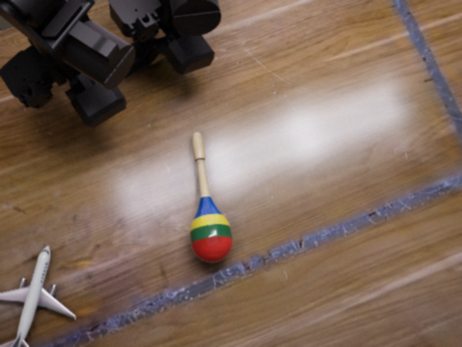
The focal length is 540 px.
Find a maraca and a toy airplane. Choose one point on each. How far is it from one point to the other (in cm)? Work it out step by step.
Maraca: pixel (203, 230), depth ≈ 70.8 cm
Toy airplane: pixel (42, 298), depth ≈ 72.1 cm
Difference across the image ≈ 23.5 cm
Depth difference = 72.1 - 70.8 = 1.3 cm
Distance = √(difference across the image² + depth difference²) = √(23.5² + 1.3²) = 23.5 cm
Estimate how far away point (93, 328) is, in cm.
72.6
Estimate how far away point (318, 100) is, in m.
0.817
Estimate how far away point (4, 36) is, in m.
0.825
